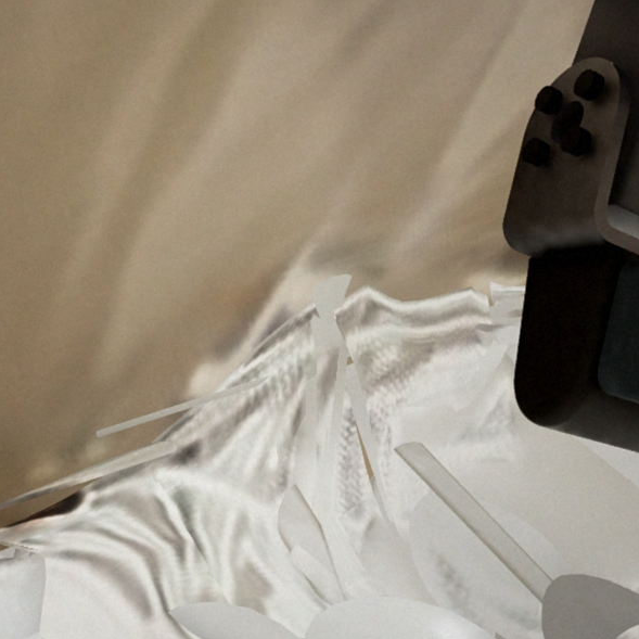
Which one's nearer, point (x=527, y=345) or point (x=160, y=344)?
point (x=527, y=345)

From where this photo was taken, how far away is point (x=58, y=512)?
roughly 14.3cm

What's the distance to point (x=375, y=495) from the camera position?
roughly 17.8cm

